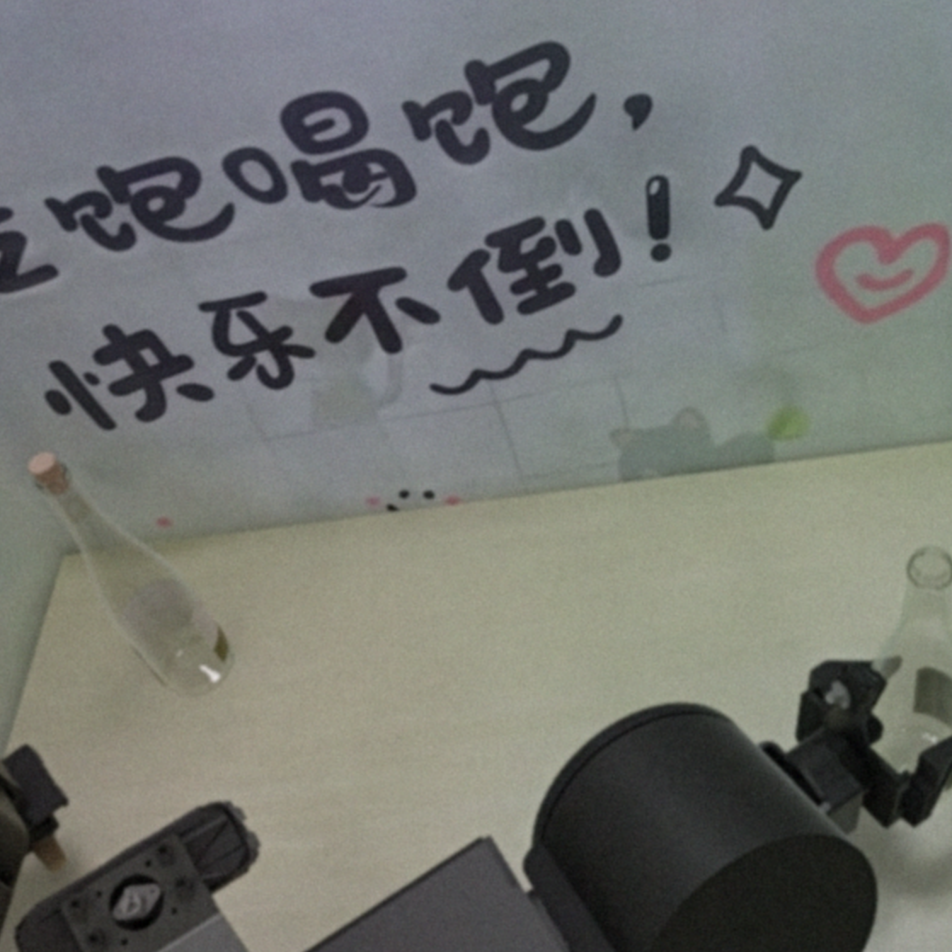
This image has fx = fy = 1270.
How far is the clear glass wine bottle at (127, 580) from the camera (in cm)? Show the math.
Real size ≈ 6.4 cm
Opposite edges: (100, 601), (159, 557)
Size in the image = √((159 - 100)² + (601 - 557)²) = 74 px
Distance from the camera = focal length × real size / size in the image = 1270 × 6.4 / 74 = 109.8 cm
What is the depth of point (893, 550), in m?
1.22
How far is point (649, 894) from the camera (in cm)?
50.7
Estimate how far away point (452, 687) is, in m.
1.21
